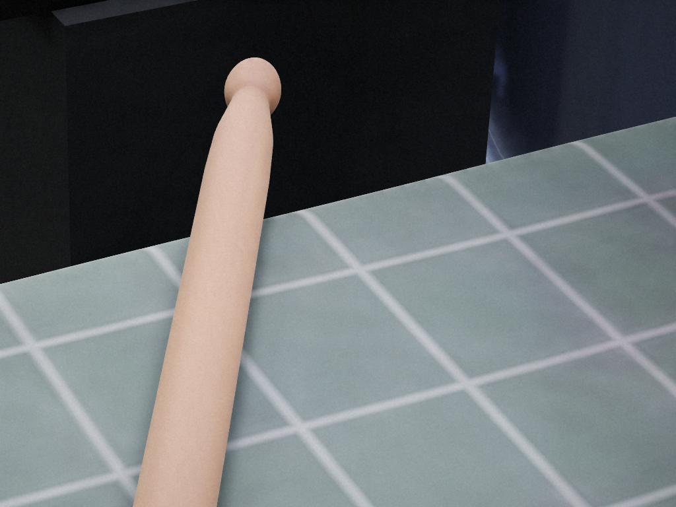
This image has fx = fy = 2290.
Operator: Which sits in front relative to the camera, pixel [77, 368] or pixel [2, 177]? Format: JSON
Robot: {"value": "pixel [77, 368]"}
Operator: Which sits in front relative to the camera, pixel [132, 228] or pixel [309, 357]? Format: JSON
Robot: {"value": "pixel [309, 357]"}
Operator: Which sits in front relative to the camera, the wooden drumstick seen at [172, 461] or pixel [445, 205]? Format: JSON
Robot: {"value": "wooden drumstick seen at [172, 461]"}
